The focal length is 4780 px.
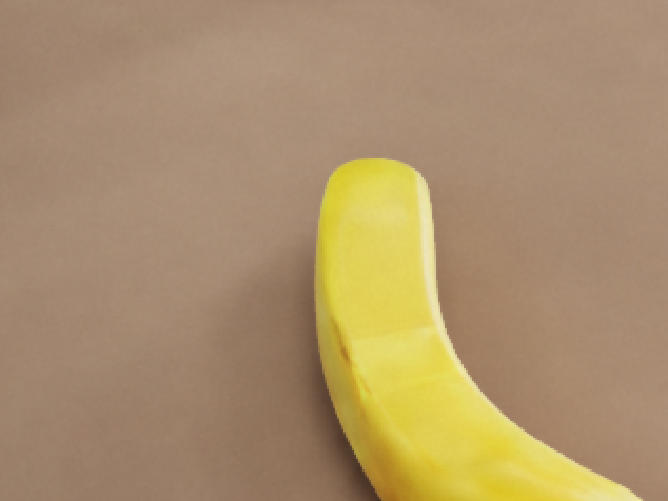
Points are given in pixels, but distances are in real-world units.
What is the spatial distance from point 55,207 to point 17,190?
0.045 feet

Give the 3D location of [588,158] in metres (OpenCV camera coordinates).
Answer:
(0.076, -0.027, 1.415)

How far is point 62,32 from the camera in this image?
1459 millimetres

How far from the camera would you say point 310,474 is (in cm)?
130.3

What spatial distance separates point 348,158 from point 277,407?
0.375ft

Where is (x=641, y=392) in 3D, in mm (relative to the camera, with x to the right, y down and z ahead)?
(86, 40, 1333)

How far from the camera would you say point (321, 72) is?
1.45 meters

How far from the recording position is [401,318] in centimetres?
129.5

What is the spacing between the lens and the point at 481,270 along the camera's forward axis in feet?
4.51

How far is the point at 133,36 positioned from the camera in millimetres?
1458

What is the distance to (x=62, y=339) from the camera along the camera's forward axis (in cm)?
134.6

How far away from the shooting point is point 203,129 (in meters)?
1.42

